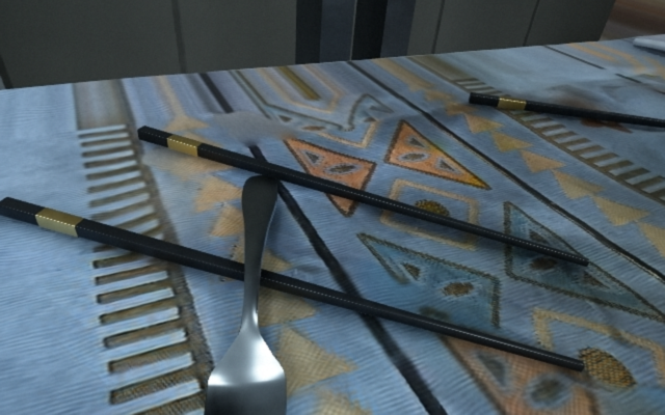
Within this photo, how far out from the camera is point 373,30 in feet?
2.027

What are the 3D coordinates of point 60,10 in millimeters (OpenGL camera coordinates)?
(-666, 483, -1097)

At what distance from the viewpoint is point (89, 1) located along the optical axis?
111.0 cm

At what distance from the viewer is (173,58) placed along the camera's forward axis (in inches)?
49.84

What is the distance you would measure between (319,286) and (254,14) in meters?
1.280

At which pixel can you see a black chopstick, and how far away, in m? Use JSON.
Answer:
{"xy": [502, 103], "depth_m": 0.332}

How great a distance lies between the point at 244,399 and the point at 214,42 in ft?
4.288

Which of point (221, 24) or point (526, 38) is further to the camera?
point (526, 38)

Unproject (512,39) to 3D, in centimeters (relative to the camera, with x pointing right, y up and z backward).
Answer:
(69.7, 64.9, -173.0)

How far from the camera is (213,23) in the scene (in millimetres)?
1256

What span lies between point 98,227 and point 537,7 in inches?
74.90

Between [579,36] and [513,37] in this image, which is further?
[579,36]

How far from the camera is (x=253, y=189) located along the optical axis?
8.64 inches

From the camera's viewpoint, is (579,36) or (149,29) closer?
(149,29)

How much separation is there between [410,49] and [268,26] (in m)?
0.525

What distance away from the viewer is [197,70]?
131.2 centimetres

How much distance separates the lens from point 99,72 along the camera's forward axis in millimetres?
1209

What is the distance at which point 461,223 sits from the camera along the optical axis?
21.0 centimetres

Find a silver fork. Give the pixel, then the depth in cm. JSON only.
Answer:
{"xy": [253, 374], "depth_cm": 14.0}
